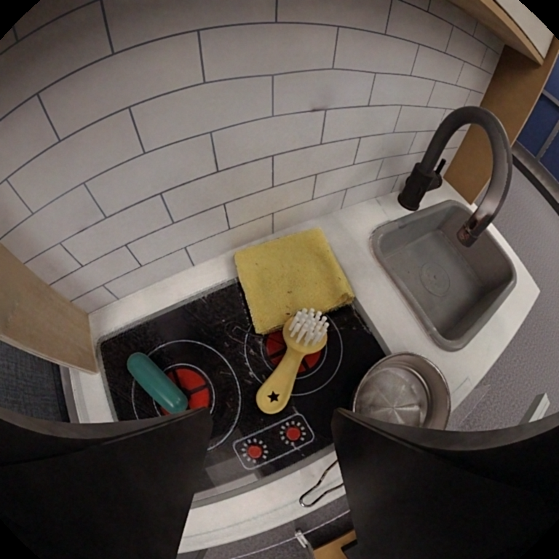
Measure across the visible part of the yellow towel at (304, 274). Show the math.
Physical size ≈ 10.3 cm
Edges: (245, 294), (338, 263)
Size in pixels = √((338 - 245)² + (294 - 263)²) = 98 px
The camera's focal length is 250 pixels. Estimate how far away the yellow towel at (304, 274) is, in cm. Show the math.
Depth = focal length · physical size / size in pixels = 250 · 10.3 / 98 = 26.3 cm
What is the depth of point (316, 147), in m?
0.21
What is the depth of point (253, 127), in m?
0.17
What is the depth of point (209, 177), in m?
0.19
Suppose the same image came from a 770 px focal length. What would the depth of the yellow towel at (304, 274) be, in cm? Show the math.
Depth = focal length · physical size / size in pixels = 770 · 10.3 / 98 = 80.9 cm
